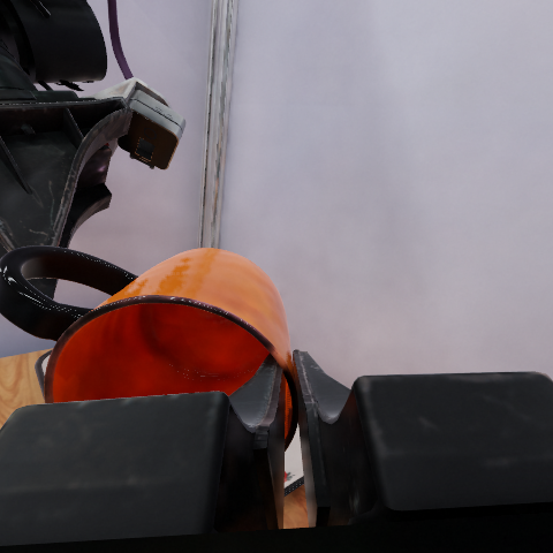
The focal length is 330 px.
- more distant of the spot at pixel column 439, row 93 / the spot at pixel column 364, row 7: the spot at pixel column 364, row 7
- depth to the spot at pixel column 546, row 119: 26.9 cm
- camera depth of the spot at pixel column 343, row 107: 42.3 cm
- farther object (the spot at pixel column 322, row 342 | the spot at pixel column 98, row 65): the spot at pixel column 322, row 342
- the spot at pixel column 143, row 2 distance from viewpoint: 51.6 cm
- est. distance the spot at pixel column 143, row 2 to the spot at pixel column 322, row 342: 52.3 cm
